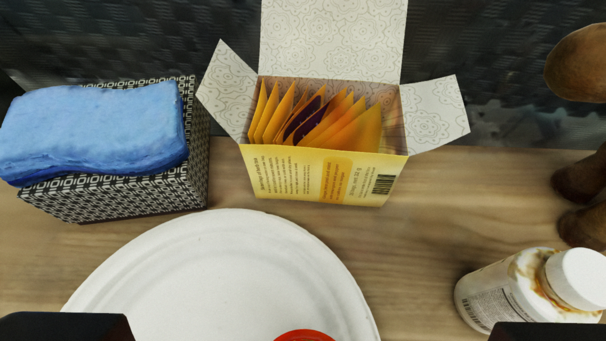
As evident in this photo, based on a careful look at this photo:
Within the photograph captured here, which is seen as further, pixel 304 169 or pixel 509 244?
pixel 509 244

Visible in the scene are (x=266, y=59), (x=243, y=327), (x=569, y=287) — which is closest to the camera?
(x=569, y=287)

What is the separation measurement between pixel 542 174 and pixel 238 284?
0.954ft

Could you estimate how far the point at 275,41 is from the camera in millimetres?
218

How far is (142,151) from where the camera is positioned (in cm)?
17.9

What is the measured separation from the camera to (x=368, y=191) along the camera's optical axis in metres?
0.218

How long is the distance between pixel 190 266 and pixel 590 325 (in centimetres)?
22.6

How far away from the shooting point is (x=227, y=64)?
19.5 cm

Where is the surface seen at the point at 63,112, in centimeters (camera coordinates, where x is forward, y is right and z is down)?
(19.2, -16.3, -3.9)

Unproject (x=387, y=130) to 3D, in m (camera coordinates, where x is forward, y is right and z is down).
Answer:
(0.241, 0.072, -0.035)

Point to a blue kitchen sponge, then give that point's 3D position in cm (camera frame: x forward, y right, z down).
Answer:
(72, 134), at (18.4, -15.0, -2.3)

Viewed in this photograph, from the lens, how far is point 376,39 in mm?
213

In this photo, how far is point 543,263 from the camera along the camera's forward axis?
0.483 feet

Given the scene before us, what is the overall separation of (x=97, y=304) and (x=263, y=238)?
4.69 inches

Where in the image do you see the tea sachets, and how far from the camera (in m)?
(348,121), 0.217 m

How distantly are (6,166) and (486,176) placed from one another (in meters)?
0.364

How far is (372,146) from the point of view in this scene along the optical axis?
0.248m

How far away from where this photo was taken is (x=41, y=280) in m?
0.215

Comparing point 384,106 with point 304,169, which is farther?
point 384,106
